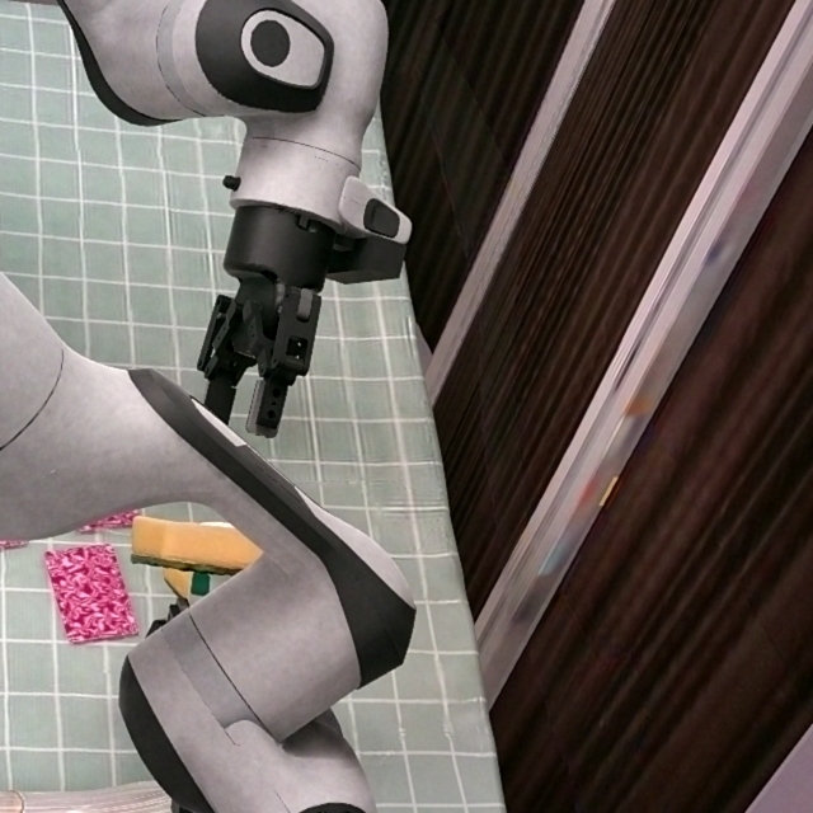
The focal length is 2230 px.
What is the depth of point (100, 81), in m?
1.62
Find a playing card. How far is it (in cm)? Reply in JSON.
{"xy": [94, 588], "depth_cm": 176.3}
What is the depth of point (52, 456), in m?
1.13
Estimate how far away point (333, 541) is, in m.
1.26
